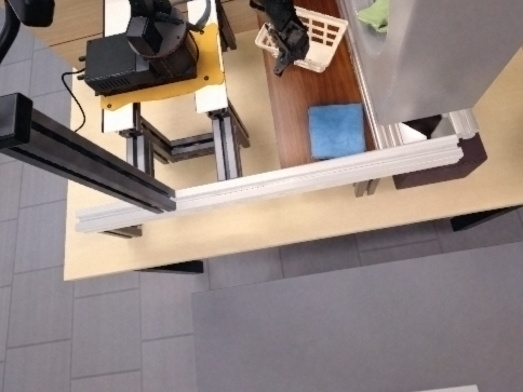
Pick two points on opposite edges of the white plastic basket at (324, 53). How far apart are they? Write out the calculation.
Actual size ~ 10.0 cm
Edges: (306, 67), (321, 14)
Size in pixels = sqrt((321 - 306)**2 + (67 - 14)**2) = 55 px
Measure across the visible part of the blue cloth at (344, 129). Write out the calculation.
Actual size ~ 9.7 cm
Edges: (310, 133), (364, 128)
Size in pixels = sqrt((364 - 310)**2 + (133 - 128)**2) = 54 px
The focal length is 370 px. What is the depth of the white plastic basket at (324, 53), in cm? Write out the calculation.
Distance = focal length * actual size / size in pixels = 370 * 10.0 / 55 = 67.3 cm
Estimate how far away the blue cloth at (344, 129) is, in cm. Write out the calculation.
Distance = focal length * actual size / size in pixels = 370 * 9.7 / 54 = 66.5 cm
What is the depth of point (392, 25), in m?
0.44
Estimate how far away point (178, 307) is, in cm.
148.4
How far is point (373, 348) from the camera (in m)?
0.67
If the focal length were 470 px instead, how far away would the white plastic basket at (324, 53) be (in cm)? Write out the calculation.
Distance = focal length * actual size / size in pixels = 470 * 10.0 / 55 = 85.5 cm
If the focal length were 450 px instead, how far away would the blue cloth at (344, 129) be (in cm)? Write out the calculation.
Distance = focal length * actual size / size in pixels = 450 * 9.7 / 54 = 80.8 cm
